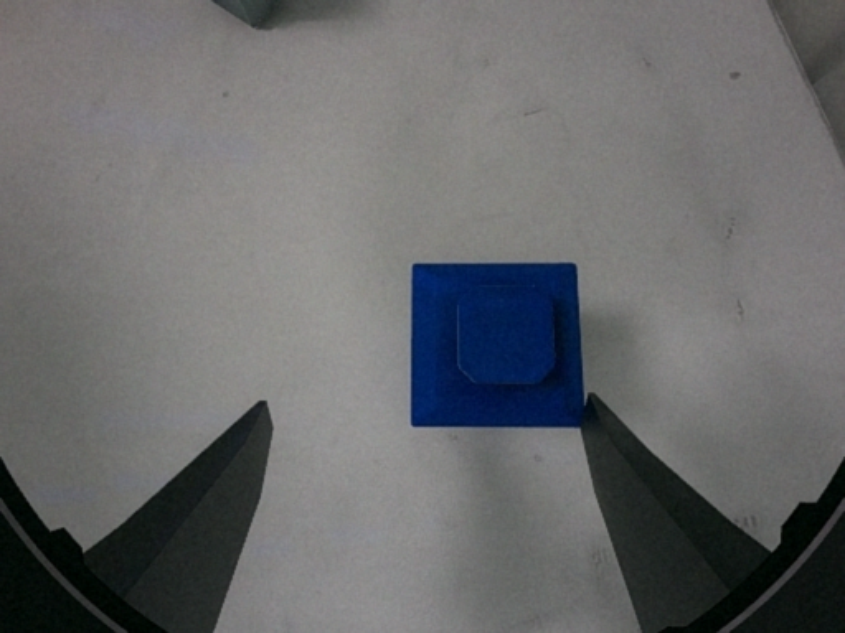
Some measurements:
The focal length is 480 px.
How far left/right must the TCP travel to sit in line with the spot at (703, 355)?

114 mm right

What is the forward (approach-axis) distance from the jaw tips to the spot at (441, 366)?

13 mm

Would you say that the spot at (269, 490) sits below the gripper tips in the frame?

yes

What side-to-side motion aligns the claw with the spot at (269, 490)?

62 mm left

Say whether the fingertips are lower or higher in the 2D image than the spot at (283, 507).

higher

